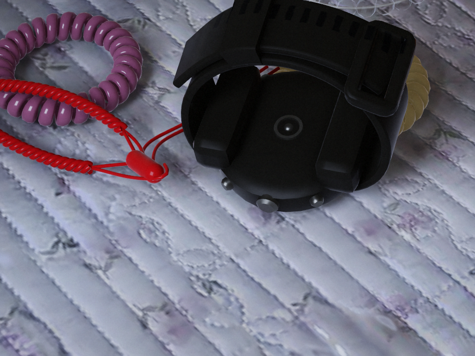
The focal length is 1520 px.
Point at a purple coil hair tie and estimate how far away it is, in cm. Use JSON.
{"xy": [113, 93], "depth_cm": 50.6}
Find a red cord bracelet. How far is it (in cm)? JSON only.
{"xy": [143, 169], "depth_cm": 46.8}
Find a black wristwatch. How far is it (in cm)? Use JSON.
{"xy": [271, 158], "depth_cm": 47.4}
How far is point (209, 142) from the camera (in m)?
0.47
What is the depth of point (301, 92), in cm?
48.7
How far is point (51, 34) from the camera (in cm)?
53.2
